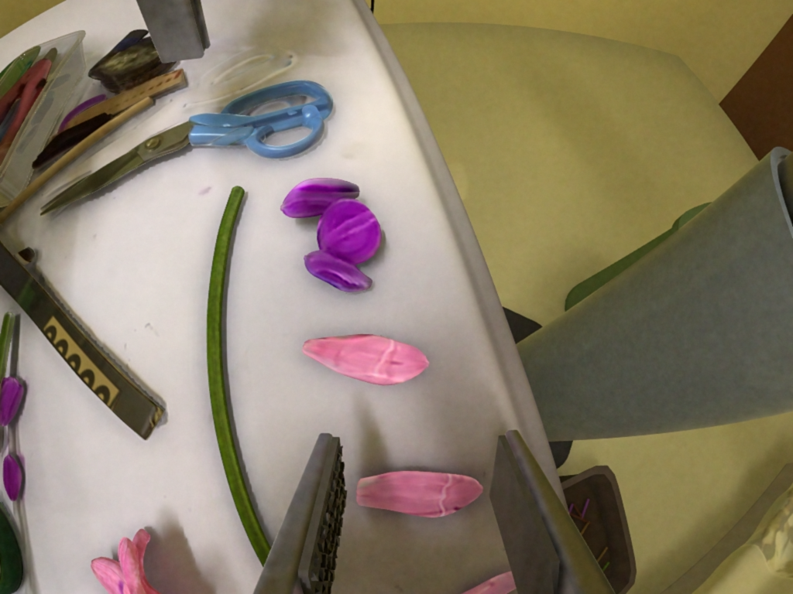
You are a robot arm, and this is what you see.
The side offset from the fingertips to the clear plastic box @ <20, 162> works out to 271 mm to the left.
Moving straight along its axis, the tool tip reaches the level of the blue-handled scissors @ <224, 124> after 119 mm.
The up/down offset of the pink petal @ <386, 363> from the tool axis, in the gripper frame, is 10 mm up.
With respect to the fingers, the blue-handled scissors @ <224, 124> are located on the left.
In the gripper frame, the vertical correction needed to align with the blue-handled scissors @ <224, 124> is 130 mm up.
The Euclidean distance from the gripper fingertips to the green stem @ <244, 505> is 80 mm.
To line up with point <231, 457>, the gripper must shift left.
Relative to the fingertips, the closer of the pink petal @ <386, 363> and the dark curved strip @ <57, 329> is the pink petal.
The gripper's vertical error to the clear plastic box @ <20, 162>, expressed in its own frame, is 130 mm up.
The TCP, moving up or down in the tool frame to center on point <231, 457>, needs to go 21 mm down.
